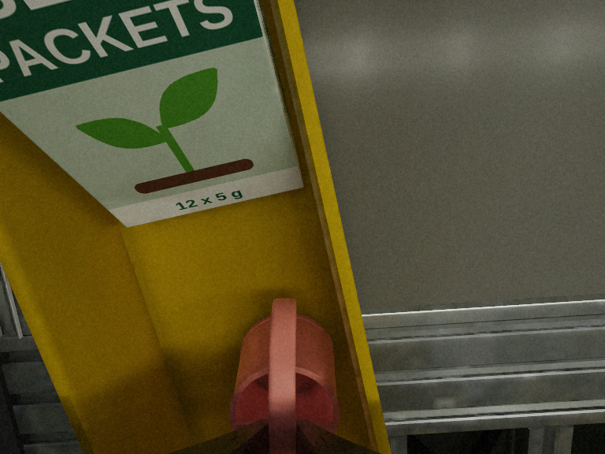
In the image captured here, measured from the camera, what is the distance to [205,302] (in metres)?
0.250

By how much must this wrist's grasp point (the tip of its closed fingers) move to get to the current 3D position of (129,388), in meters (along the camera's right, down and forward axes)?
(-0.078, -0.009, 0.021)

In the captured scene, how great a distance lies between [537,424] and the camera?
281 mm

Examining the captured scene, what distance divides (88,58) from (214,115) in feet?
0.134

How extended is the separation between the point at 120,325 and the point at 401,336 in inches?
6.52

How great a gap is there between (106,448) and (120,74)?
0.154m

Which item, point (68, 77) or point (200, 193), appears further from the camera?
point (200, 193)

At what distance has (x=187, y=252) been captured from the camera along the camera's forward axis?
0.794ft

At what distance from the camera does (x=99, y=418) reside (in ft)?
0.600

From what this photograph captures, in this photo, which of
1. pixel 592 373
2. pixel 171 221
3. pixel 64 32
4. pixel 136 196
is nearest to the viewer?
pixel 64 32

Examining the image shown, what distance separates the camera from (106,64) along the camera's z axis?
4.80 inches

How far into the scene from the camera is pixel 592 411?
0.279 m

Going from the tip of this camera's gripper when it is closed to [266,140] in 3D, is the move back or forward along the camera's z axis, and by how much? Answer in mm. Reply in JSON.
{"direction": "back", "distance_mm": 28}

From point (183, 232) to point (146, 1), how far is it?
146mm

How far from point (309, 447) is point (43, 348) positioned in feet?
0.354

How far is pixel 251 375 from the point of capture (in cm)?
19.4

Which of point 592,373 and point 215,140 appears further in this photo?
point 592,373

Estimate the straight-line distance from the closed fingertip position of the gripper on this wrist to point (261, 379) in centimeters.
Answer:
6.4

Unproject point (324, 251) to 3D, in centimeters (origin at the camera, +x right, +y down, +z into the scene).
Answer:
(1.3, 1.4, 24.1)

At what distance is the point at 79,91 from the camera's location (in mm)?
128

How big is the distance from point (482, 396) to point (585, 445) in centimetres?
124.4

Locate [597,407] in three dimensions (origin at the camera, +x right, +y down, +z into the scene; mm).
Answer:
(197, 121, 285)

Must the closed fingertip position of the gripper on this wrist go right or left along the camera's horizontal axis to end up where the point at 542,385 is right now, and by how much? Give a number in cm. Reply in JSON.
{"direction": "right", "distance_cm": 16.1}

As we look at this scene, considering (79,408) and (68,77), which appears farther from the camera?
(79,408)

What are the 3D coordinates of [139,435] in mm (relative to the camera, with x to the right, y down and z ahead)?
(-80, 103, 211)

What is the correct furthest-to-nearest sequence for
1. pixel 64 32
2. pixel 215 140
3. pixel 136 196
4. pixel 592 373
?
pixel 592 373
pixel 136 196
pixel 215 140
pixel 64 32

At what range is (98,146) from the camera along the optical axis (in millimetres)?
149
